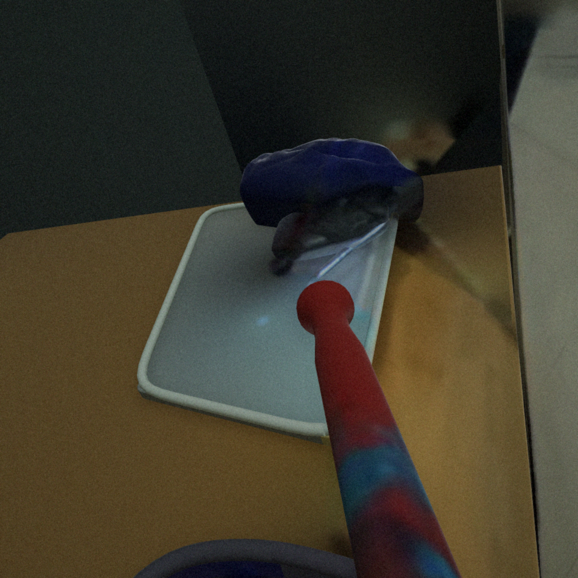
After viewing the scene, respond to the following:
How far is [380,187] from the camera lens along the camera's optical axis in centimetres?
36.2

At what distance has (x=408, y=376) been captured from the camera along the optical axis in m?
0.263

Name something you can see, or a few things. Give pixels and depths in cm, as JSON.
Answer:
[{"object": "red rod", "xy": [407, 539], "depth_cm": 12.6}, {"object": "blue cloth", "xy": [335, 175], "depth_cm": 36.8}]

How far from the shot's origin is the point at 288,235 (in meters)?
0.363

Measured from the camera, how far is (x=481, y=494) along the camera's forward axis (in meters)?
0.204

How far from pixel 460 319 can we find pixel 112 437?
0.204 meters

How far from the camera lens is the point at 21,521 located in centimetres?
25.9

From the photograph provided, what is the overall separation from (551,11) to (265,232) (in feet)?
0.804

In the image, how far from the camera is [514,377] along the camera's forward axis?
0.244 m

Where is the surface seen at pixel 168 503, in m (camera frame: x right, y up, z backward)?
(-0.057, -0.101, -0.242)

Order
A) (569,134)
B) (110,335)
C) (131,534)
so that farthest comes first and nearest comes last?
1. (110,335)
2. (569,134)
3. (131,534)

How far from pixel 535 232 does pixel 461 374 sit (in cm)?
8.1

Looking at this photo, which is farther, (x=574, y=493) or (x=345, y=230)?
(x=345, y=230)

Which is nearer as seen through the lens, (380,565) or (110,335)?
(380,565)

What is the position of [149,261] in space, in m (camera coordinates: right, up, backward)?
(-0.122, 0.024, -0.452)

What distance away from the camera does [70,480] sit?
0.272 metres

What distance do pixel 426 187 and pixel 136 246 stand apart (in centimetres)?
26.6

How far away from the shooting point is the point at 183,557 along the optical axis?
0.174 meters
